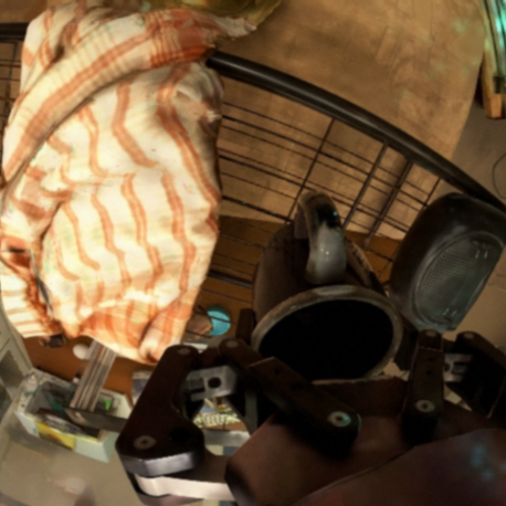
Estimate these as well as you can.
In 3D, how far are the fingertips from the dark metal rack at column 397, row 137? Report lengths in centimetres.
14.5 cm
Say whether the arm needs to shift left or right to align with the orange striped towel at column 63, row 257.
left
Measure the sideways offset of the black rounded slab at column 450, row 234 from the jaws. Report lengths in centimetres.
right by 11.5 cm
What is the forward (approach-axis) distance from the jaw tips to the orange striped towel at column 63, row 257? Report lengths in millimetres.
62 mm
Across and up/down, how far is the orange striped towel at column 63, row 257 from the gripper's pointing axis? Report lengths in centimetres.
left by 20.1 cm; up by 2.1 cm
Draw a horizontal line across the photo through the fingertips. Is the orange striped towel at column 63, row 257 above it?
yes
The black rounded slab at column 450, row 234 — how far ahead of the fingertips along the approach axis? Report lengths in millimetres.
39 mm
